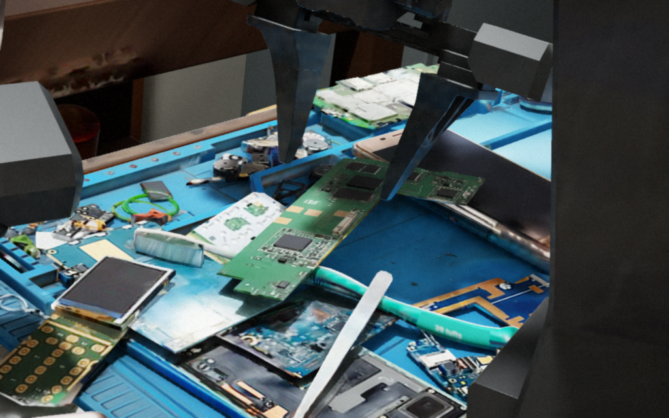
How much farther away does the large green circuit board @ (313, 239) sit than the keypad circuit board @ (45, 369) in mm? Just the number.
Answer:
96
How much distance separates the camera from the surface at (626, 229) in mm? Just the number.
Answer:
307
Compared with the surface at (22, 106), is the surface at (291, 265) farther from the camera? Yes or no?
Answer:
yes
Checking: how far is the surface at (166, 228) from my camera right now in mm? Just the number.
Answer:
680
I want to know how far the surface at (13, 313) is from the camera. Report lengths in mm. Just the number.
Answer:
604
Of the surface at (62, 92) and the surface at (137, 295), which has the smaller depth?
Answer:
surface at (137, 295)
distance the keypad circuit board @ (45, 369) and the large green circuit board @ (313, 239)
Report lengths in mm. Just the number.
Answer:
157
